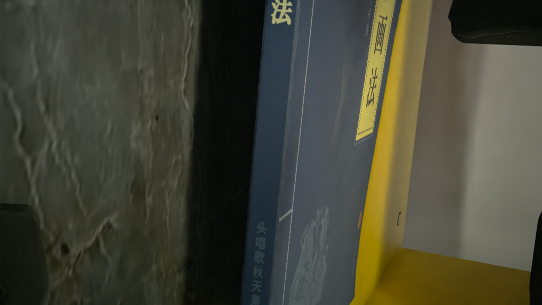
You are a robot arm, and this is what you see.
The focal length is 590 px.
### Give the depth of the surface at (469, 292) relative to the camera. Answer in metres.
Its depth is about 0.368 m.

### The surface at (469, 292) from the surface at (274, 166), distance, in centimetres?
About 28.4 cm.

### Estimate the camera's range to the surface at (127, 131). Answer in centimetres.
I'd estimate 12.6 cm.

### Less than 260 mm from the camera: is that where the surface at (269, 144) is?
Yes

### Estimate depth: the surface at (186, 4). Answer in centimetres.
About 14.1 cm.

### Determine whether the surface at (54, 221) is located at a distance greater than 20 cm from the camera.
No

